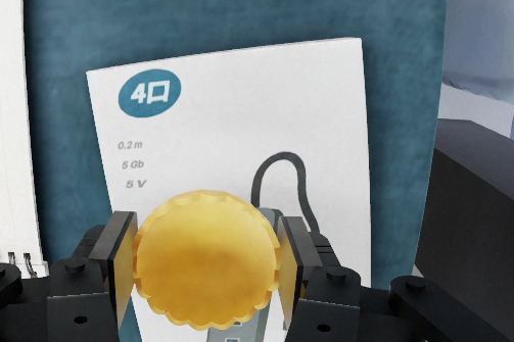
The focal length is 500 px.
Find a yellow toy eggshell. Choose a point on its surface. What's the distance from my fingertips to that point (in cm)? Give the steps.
Where the fingertips would meet: pixel (207, 248), depth ≈ 15.3 cm
Yellow toy eggshell: pixel (184, 267), depth ≈ 16.5 cm
Forward = object depth - fingertip depth = 16.5 - 15.3 = 1.2 cm
Right of the fingertips ≈ -0.8 cm
Down from the fingertips ≈ 0.9 cm
Straight-line distance = sqrt(forward^2 + right^2 + down^2) = sqrt(1.2^2 + (-0.8)^2 + 0.9^2) = 1.7 cm
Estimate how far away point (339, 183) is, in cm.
20.3
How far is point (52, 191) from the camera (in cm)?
22.8
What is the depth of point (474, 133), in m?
0.584
